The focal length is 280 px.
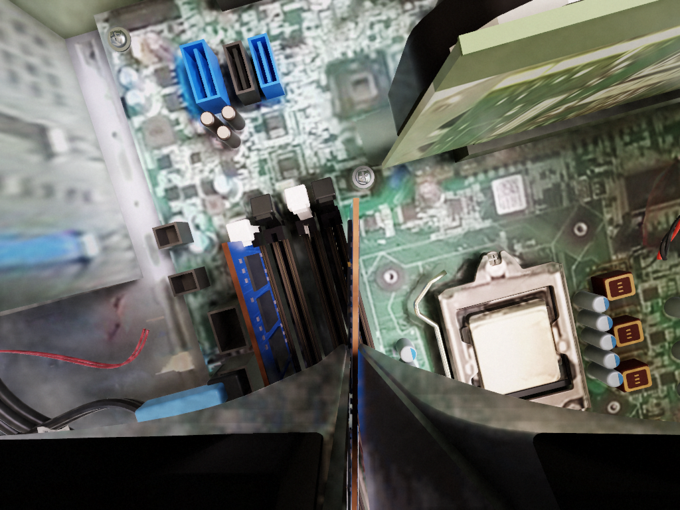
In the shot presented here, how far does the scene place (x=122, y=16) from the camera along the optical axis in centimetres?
10.1

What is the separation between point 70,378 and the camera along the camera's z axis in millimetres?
121

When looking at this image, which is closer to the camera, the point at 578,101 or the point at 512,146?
the point at 578,101

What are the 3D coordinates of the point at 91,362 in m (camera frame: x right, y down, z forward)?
(-0.102, 0.045, 0.114)

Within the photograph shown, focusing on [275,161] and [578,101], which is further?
[275,161]

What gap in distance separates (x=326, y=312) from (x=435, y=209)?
0.06 metres

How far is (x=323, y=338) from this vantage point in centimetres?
11.1

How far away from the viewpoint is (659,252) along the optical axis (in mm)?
98

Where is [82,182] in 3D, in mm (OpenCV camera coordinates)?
(-93, -26, 100)

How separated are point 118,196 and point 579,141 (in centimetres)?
18.3

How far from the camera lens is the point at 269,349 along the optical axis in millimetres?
86

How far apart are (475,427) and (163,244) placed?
0.11m

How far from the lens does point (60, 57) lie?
0.10 metres

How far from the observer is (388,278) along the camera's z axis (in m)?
0.11

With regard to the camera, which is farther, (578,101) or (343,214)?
(343,214)

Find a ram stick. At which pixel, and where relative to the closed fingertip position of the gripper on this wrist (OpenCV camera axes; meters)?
[256, 316], offset (-0.029, -0.016, -0.011)

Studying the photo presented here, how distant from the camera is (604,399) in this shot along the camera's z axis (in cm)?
11.3

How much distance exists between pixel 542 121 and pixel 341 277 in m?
0.08
